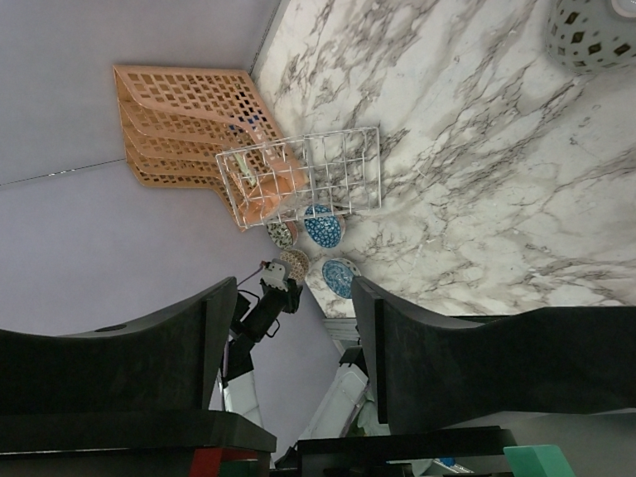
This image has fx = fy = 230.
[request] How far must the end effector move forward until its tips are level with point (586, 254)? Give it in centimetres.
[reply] 10.5 centimeters
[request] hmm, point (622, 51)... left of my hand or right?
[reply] Right
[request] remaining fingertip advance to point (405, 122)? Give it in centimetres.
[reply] 32.4 centimeters
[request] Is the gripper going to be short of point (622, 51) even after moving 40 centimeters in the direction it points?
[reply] No
